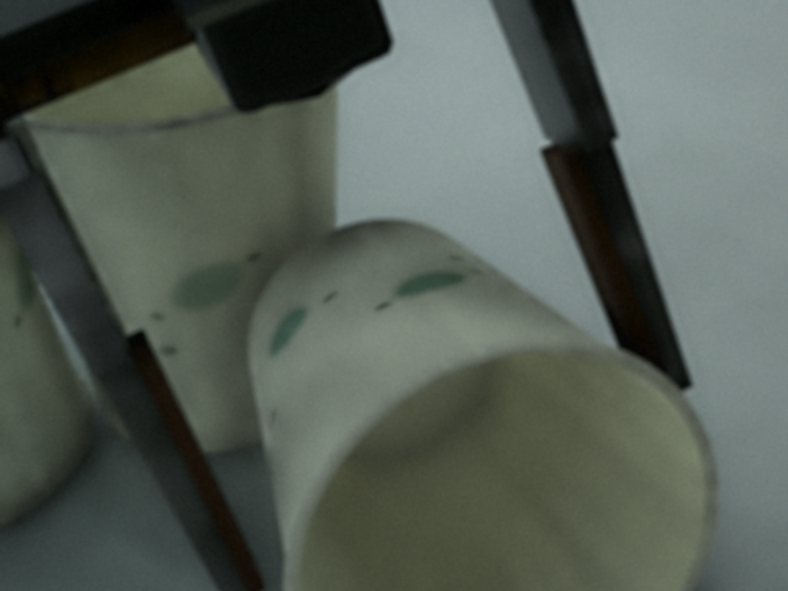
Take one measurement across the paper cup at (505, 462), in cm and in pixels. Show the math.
Actual span ≈ 7.4 cm
Endpoints: (268, 462), (715, 462)
Apparent span = 715 − 268 = 447 px
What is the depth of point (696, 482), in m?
0.284
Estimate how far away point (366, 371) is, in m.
0.264
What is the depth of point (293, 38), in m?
0.221
